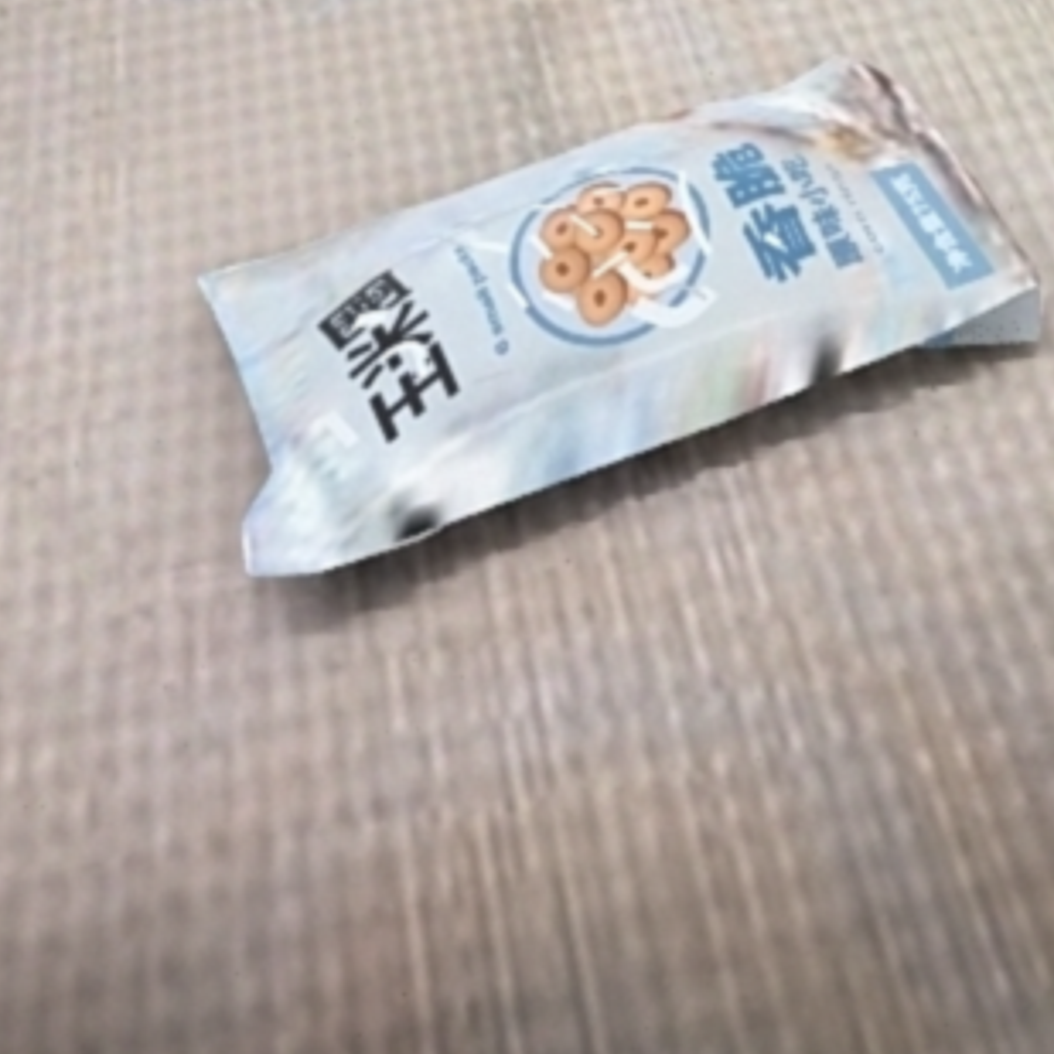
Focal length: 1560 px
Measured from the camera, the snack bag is 340 millimetres away.
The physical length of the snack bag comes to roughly 178 millimetres.
